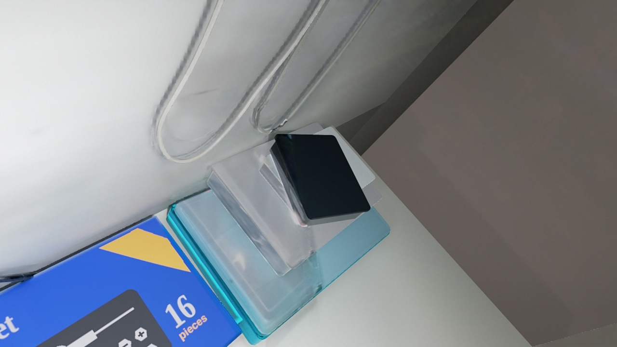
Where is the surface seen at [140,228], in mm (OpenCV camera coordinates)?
(-170, 55, 389)

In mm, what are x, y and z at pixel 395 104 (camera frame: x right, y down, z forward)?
(229, -183, 1019)

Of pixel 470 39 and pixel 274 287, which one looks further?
pixel 470 39

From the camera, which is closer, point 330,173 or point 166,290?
point 166,290

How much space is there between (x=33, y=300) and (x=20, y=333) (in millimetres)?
26

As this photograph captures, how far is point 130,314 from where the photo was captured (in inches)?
13.40

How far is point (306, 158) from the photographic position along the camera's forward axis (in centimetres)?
43.7

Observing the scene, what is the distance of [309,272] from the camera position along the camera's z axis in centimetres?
45.7

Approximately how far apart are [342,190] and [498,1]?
2.316ft

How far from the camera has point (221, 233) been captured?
0.428m

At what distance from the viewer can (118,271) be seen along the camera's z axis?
14.01 inches

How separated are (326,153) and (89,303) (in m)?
0.281

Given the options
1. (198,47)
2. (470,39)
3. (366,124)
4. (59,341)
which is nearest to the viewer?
(198,47)

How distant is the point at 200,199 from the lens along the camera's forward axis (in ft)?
1.444

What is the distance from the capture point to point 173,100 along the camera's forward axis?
0.246 m

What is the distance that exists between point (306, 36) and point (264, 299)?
267mm

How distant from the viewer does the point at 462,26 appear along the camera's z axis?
80.5cm
